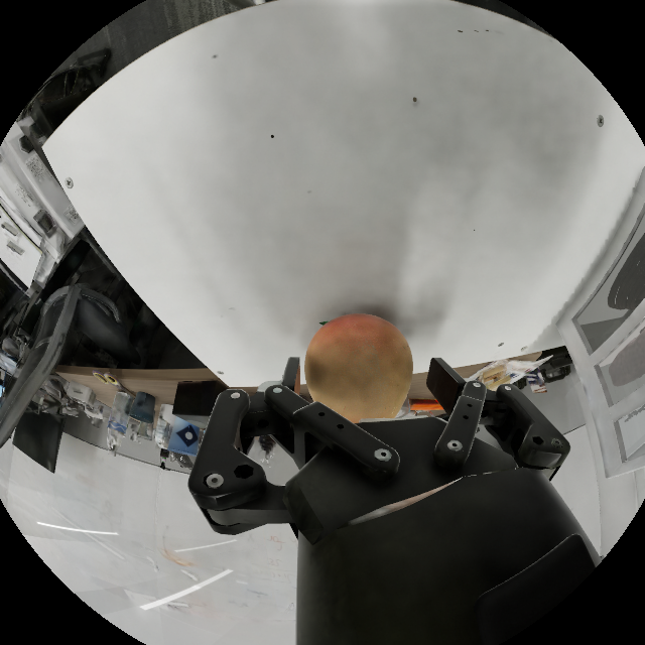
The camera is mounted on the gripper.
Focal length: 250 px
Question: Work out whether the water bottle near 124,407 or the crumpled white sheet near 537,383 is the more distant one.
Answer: water bottle

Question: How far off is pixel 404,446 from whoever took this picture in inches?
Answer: 3.1

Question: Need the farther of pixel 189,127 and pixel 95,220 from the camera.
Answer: pixel 95,220

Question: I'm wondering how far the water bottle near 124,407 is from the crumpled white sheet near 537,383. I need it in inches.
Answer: 44.5

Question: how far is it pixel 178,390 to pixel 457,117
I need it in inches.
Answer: 22.7

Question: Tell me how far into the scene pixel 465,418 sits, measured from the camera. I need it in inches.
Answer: 3.2

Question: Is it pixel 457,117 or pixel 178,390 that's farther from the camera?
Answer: pixel 178,390

